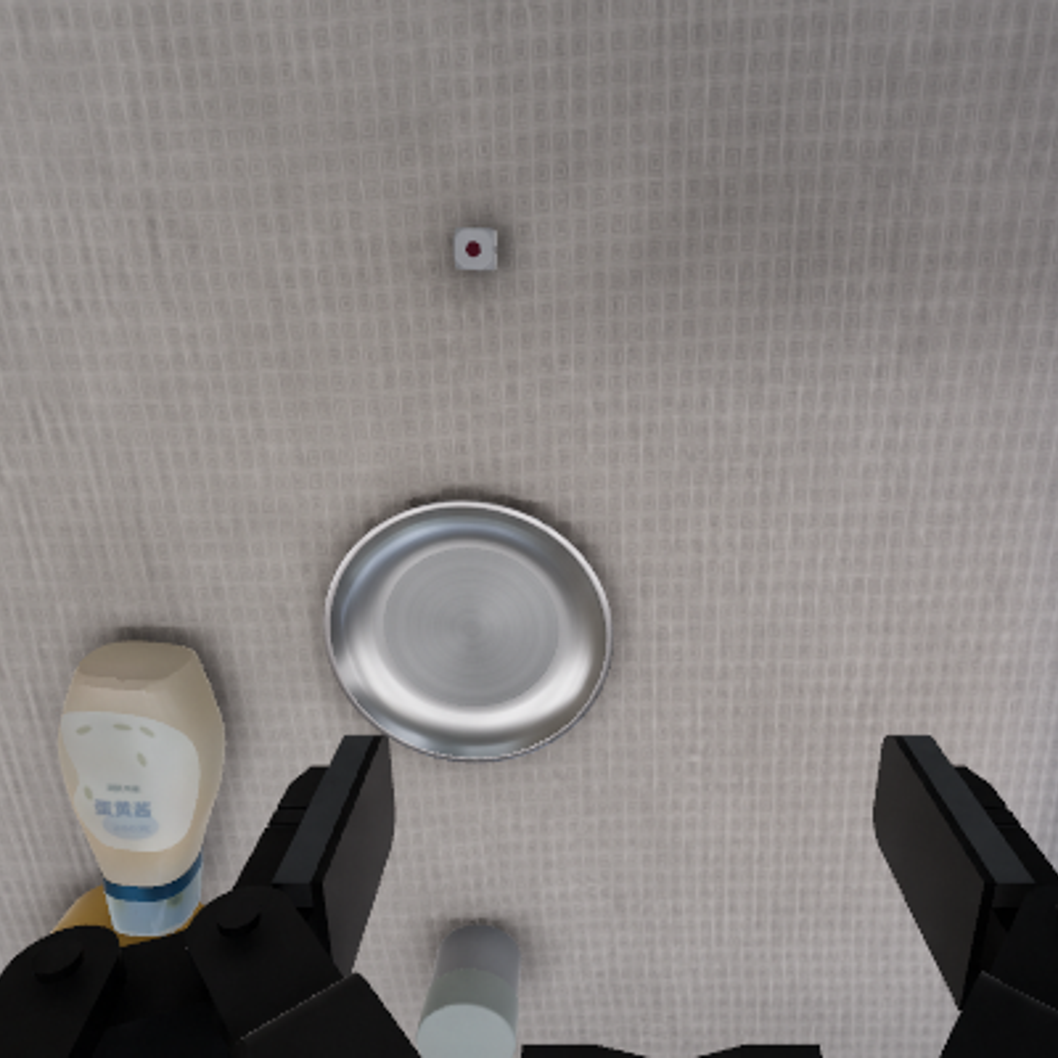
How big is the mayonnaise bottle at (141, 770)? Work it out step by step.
Real size: about 13.1 cm
Edges: (141, 640), (141, 901)
Size in the image = 901 - 640 = 261 px
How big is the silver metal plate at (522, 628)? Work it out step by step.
Real size: about 14.0 cm
Edges: (323, 632), (613, 632)
Size in the image = 613 - 323 = 290 px
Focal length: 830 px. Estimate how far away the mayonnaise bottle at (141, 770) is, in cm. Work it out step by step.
Distance from the camera = focal length * real size / size in the image = 830 * 13.1 / 261 = 41.7 cm
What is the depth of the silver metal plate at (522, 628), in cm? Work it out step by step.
Distance from the camera = focal length * real size / size in the image = 830 * 14.0 / 290 = 40.1 cm
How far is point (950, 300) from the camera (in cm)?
35.8
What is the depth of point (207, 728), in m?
0.40
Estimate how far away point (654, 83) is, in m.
0.33
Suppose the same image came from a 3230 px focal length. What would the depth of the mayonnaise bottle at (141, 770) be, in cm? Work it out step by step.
Distance from the camera = focal length * real size / size in the image = 3230 * 13.1 / 261 = 162.1 cm
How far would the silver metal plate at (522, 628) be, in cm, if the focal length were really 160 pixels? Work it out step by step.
Distance from the camera = focal length * real size / size in the image = 160 * 14.0 / 290 = 7.7 cm
